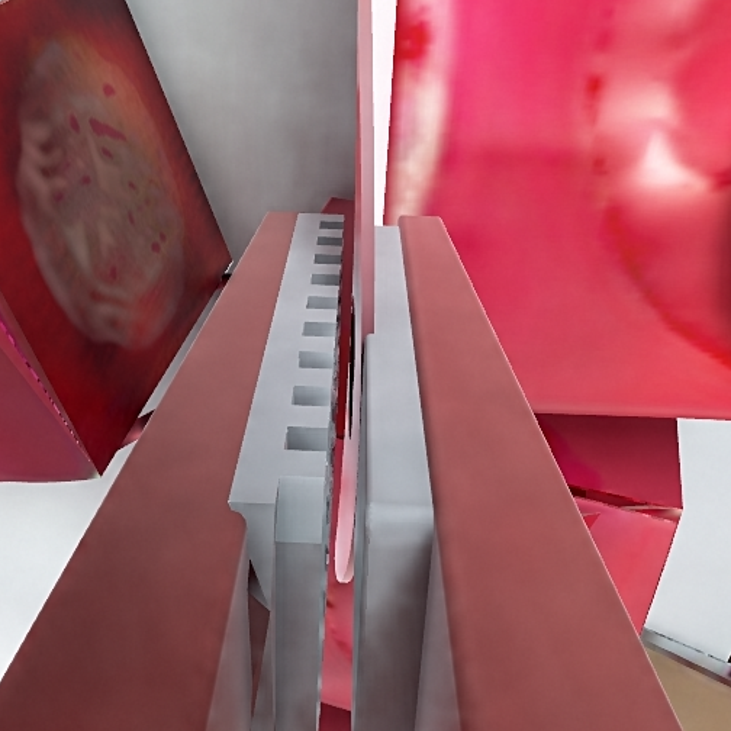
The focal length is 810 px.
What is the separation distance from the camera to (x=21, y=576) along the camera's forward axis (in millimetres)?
373

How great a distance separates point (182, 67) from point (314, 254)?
161 millimetres

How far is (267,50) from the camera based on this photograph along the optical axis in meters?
0.194

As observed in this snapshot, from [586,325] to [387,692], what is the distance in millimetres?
78

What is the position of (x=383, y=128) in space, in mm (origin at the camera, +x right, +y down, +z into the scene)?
(2, -26, 88)

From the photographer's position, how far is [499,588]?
3.2 cm

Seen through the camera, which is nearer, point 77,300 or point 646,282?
point 646,282

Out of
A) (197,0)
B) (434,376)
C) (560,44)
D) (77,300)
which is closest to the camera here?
(434,376)

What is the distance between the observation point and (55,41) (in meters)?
0.163

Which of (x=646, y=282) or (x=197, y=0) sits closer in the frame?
(x=646, y=282)

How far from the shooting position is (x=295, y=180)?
0.709 ft

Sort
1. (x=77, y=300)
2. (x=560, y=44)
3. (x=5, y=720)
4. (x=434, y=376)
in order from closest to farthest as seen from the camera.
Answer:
1. (x=5, y=720)
2. (x=434, y=376)
3. (x=560, y=44)
4. (x=77, y=300)

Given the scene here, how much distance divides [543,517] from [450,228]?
0.070 m

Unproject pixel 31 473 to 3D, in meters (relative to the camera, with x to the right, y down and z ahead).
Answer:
(-0.071, 0.023, 0.174)

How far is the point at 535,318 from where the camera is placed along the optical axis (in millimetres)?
110

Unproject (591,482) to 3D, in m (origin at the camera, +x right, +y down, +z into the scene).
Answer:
(0.039, 0.020, 0.145)

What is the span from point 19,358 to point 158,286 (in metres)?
0.051

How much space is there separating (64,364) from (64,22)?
0.241 feet

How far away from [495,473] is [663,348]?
0.082m

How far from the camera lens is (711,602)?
29.4 cm

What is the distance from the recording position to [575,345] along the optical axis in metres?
0.113

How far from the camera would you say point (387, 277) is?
60 mm

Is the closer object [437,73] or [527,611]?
[527,611]
